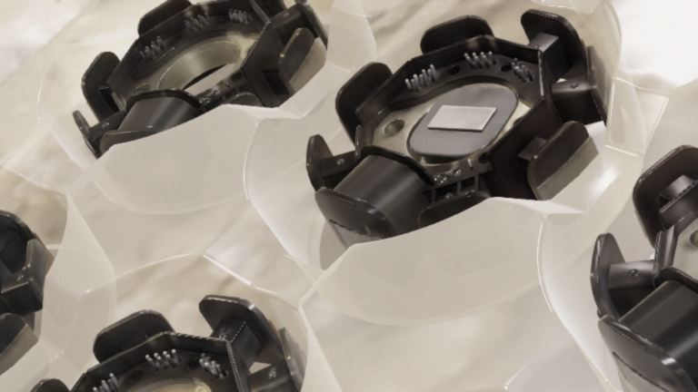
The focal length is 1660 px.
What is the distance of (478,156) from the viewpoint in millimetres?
424

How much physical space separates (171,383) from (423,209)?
7.6 centimetres

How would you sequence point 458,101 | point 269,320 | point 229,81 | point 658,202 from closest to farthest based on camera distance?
point 658,202
point 269,320
point 458,101
point 229,81

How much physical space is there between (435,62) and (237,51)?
0.305 ft

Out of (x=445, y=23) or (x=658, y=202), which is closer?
(x=658, y=202)

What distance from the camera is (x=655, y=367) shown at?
0.338 metres

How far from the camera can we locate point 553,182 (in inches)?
16.17

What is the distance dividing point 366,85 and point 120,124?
0.300 feet

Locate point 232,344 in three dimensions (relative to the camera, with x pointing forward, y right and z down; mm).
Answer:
(403, -28, 36)

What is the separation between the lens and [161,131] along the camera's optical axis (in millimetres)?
491

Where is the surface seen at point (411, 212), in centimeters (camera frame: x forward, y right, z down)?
(42.2, 1.6, 0.4)

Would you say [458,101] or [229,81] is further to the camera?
[229,81]

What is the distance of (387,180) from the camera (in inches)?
16.66

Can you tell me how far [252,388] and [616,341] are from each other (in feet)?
0.308

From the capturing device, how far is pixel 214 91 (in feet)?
1.654

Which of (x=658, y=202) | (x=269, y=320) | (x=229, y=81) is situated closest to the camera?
(x=658, y=202)

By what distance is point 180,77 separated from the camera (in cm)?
54.0

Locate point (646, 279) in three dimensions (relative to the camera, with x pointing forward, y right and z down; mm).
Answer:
(367, 66, 18)

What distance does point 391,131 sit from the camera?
0.460 metres

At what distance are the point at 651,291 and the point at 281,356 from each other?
10.2 centimetres

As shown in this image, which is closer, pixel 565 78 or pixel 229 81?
pixel 565 78

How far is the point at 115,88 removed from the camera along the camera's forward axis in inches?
20.96

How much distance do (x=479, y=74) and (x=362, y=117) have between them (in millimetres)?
34
